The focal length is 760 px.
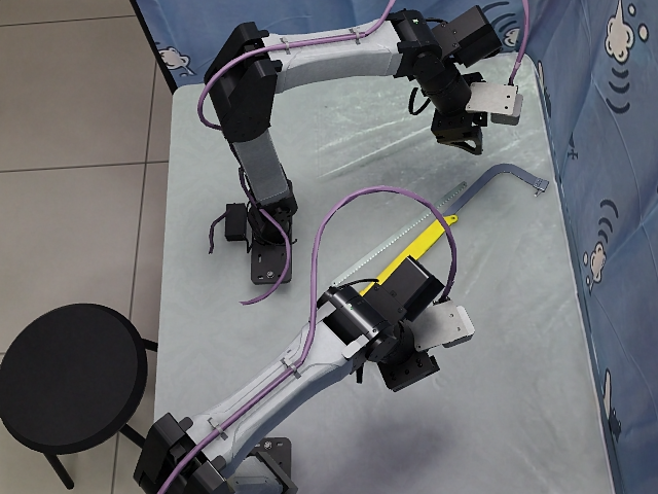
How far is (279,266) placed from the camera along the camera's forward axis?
1.30m

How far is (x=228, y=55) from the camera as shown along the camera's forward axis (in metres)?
0.96

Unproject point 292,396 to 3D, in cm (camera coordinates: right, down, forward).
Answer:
(-3.7, 15.2, 77.0)

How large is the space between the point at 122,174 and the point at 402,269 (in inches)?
65.66

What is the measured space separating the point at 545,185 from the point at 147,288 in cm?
124.0

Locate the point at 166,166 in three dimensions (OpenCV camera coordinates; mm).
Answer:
(-504, -250, 2348)

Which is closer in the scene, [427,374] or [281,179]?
[427,374]

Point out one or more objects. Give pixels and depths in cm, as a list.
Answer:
- grey metal saw blade [361,261]: 133.8 cm

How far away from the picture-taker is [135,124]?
242.7 centimetres

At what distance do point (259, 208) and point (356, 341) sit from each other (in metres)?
0.45

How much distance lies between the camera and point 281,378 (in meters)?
0.77

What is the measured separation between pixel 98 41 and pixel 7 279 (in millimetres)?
886

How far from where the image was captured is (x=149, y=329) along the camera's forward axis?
2120 mm

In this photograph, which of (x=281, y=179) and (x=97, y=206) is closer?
(x=281, y=179)

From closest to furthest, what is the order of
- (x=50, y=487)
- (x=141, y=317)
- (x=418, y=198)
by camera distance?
(x=418, y=198) → (x=50, y=487) → (x=141, y=317)

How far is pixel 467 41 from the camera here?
103.9cm

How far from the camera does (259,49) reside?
0.93 meters

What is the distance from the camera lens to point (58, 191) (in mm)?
2343
